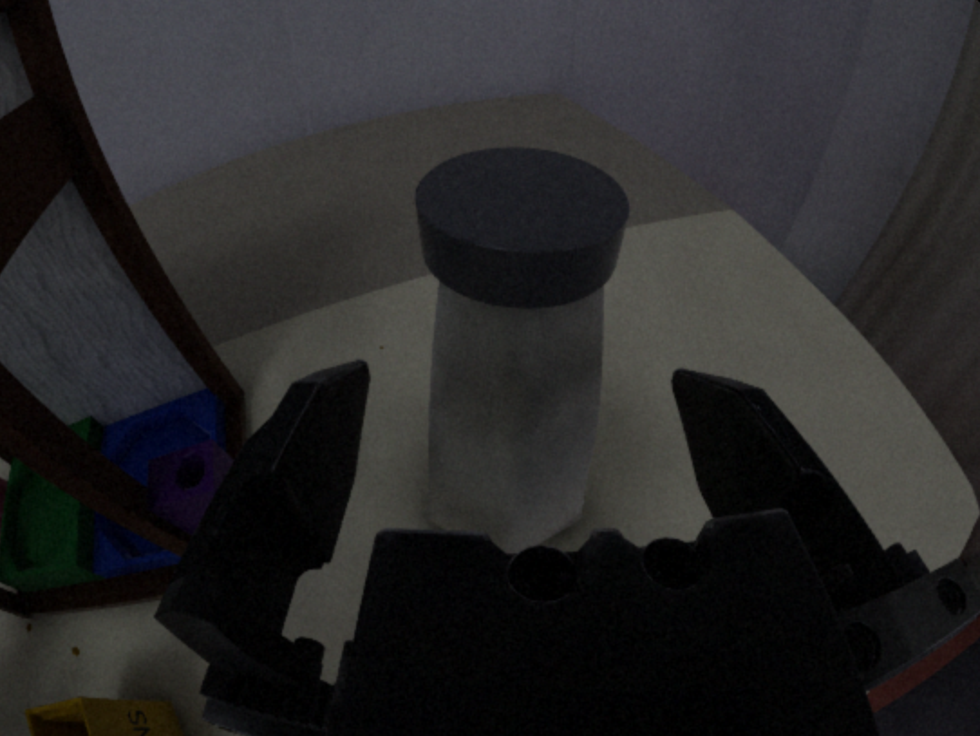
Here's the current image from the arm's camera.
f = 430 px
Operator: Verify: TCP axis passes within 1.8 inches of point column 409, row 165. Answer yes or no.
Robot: No
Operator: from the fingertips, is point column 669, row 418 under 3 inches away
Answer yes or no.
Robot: No
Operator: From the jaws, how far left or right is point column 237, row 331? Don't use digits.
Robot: Eight inches to the left
